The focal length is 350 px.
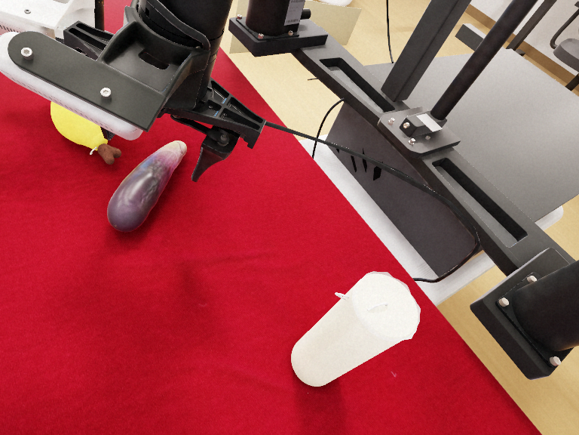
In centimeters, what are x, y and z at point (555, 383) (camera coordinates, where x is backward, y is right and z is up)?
(-137.4, 98.7, -61.9)

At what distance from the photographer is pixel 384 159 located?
73.5 centimetres

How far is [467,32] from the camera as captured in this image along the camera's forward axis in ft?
3.637

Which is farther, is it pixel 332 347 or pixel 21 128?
pixel 21 128

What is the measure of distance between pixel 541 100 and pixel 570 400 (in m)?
1.134

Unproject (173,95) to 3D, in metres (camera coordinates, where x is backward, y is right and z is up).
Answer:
(-0.248, -0.084, 0.088)

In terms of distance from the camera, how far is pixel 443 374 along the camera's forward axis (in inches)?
15.87

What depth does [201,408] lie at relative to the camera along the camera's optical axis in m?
0.309

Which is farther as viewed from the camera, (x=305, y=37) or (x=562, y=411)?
(x=562, y=411)

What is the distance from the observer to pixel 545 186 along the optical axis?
65.5 centimetres

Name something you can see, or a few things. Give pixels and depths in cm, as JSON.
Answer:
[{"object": "white candle", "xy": [341, 334], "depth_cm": 26.5}, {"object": "eggplant", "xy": [141, 186], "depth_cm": 37.1}]

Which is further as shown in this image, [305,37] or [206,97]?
[305,37]

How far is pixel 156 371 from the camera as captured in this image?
0.315m

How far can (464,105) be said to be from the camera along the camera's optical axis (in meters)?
0.758

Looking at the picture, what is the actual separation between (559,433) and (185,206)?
1.529m

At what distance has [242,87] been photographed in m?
0.618

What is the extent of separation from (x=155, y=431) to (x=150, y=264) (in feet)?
0.522

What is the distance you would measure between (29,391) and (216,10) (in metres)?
0.327
